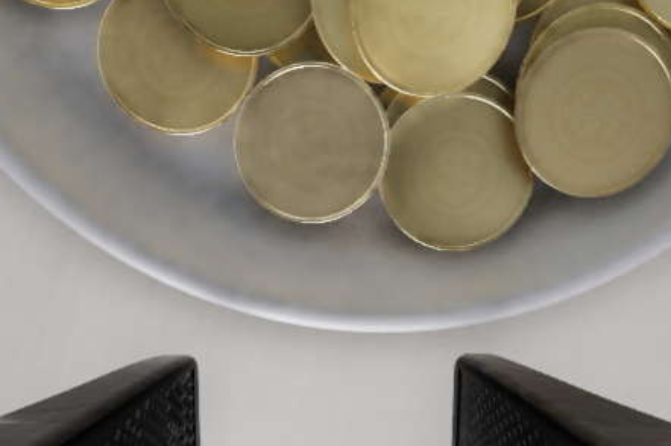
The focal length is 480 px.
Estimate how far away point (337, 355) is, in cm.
11.7
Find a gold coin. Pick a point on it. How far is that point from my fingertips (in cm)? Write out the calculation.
Where the fingertips would meet: at (326, 403), depth ≈ 8.3 cm
Gold coin: at (588, 90), depth ≈ 9.8 cm
Ahead = object depth − fingertip depth = 9.8 − 8.3 = 1.5 cm
Right of the fingertips ≈ 5.3 cm
Down from the fingertips ≈ -5.8 cm
Total distance = √(ahead² + right² + down²) = √(1.5² + 5.3² + (-5.8)²) = 8.0 cm
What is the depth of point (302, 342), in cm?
11.6
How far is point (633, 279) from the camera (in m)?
0.12
